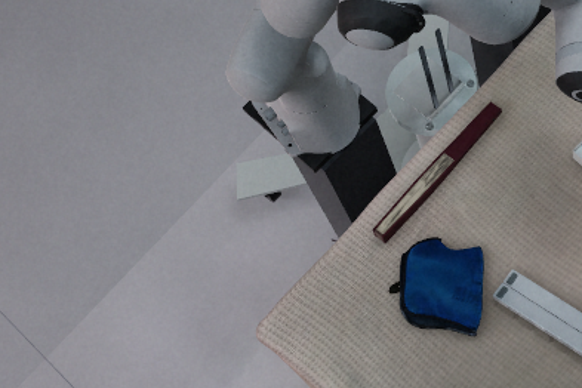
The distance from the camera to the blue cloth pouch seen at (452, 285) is 2.0 m.
